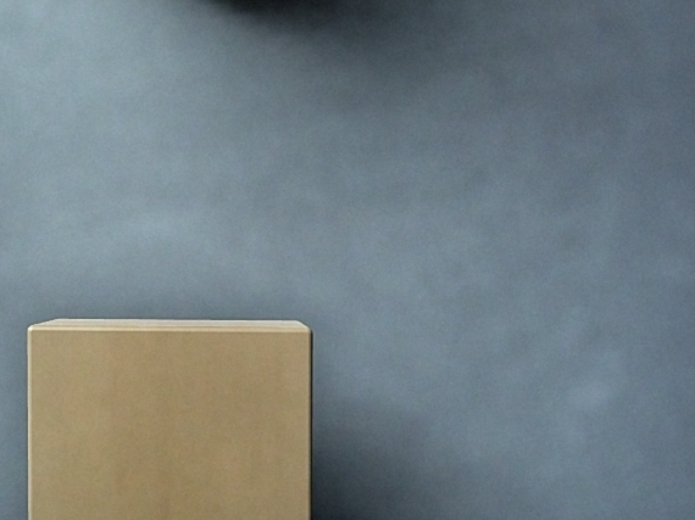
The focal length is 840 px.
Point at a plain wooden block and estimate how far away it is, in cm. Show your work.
Location: (138, 514)
Edges: (28, 505), (311, 505)
Span in pixels = 311 − 28 = 283 px
Physical span ≈ 2.9 cm
Depth = focal length × physical span ÷ span in pixels = 840 × 2.9 ÷ 283 = 8.6 cm
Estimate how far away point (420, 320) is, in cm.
11.6
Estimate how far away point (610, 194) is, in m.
0.116
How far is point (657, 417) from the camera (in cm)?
11.7
